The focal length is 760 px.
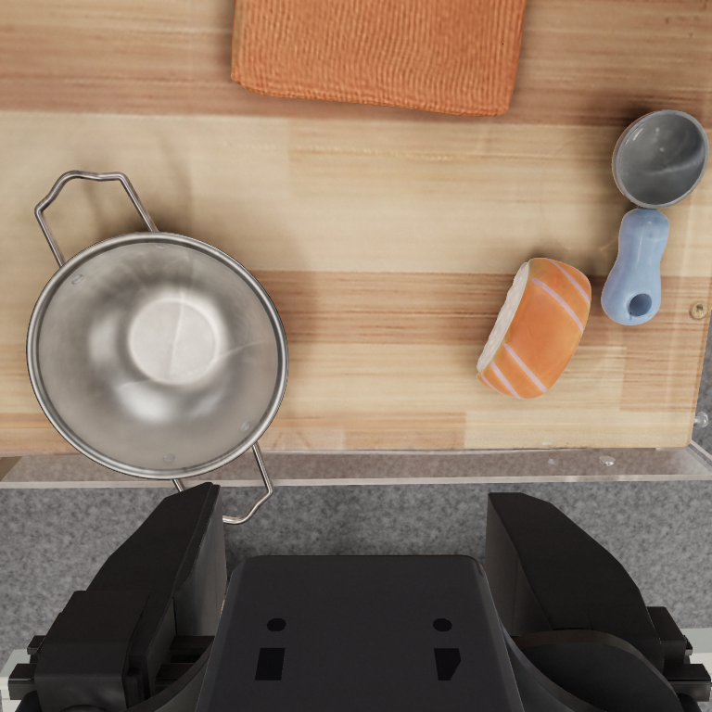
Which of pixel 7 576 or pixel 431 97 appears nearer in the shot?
pixel 431 97

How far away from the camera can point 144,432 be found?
31.0 cm

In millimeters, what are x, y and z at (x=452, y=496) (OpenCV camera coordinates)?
(128, 186, 1006)

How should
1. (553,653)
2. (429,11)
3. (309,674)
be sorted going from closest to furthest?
(309,674)
(553,653)
(429,11)

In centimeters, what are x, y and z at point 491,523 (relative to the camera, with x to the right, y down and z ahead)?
(2.6, 3.2, 14.6)

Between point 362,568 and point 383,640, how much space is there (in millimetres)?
12

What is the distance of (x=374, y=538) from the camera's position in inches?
39.92

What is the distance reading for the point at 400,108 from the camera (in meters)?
0.29

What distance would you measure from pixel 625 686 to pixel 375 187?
23.3 centimetres

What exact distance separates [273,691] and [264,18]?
0.846 ft

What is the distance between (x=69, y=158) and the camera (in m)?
0.29

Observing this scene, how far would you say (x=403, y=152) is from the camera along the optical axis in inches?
11.77

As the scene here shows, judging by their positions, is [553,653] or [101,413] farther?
[101,413]

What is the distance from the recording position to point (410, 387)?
32.6 centimetres

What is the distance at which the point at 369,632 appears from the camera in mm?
71

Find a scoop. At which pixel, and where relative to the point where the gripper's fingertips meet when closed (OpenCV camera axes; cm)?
(661, 149), offset (12.1, -11.9, 14.8)

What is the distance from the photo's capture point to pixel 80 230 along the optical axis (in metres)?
0.30

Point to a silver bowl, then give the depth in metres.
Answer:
(193, 349), 0.313 metres

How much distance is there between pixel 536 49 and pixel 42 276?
21.3cm
